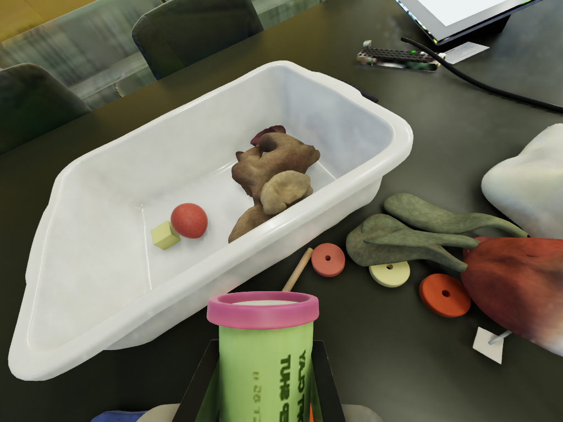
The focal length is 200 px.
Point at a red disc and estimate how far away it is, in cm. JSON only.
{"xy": [321, 253], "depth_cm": 22.9}
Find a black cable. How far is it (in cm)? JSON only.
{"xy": [522, 100], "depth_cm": 29.5}
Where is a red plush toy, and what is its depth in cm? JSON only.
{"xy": [502, 267], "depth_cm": 14.2}
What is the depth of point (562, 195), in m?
0.16
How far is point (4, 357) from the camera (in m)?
0.26
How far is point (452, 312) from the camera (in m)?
0.17
